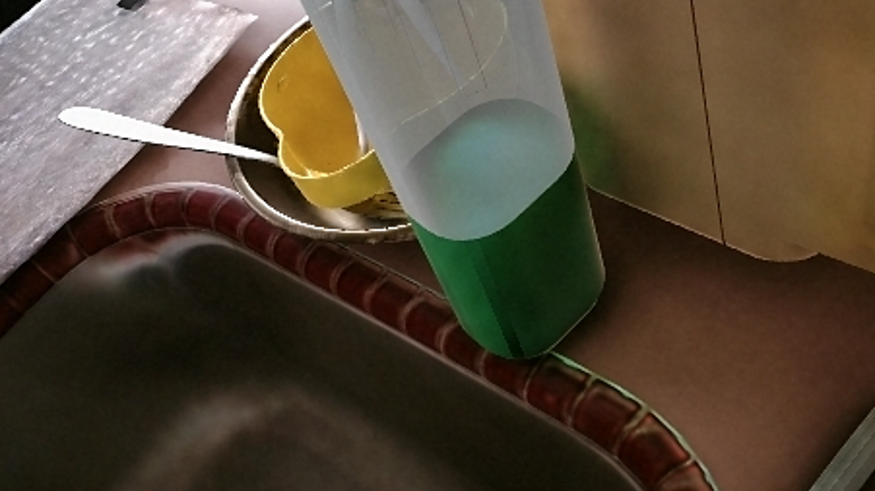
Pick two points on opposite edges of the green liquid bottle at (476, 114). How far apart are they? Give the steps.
Physical span ≈ 5.7 cm
Edges: (370, 143), (562, 92)
Apparent span = √((562 − 370)² + (143 − 92)²) = 199 px
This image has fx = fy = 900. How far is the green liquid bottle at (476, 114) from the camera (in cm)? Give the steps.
Depth = focal length × physical span ÷ apparent span = 900 × 5.7 ÷ 199 = 25.8 cm
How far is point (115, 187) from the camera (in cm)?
45.5
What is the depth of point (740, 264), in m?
0.331
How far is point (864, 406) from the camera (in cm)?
28.8
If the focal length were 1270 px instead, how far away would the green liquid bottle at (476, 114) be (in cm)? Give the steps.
Depth = focal length × physical span ÷ apparent span = 1270 × 5.7 ÷ 199 = 36.4 cm
